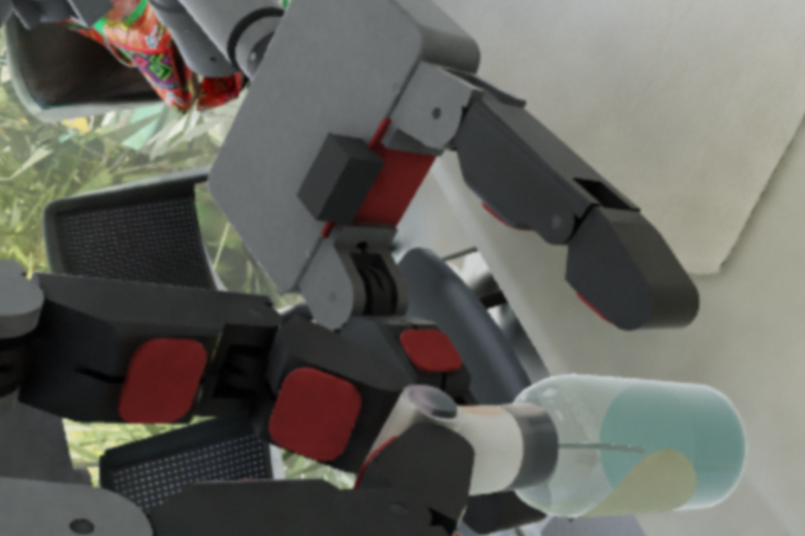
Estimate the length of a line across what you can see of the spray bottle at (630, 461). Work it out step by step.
Actual size ≈ 6.0 cm
Edge pixels: (629, 378), (631, 514)
Size in the image = sqrt((631 - 629)^2 + (514 - 378)^2) = 136 px
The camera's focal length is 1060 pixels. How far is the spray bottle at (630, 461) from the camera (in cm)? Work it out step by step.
Depth = focal length * actual size / size in the image = 1060 * 6.0 / 136 = 46.8 cm
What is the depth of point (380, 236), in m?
0.600
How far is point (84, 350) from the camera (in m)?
0.362
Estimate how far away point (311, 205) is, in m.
0.554
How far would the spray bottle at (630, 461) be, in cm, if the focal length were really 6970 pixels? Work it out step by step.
Depth = focal length * actual size / size in the image = 6970 * 6.0 / 136 = 307.5 cm
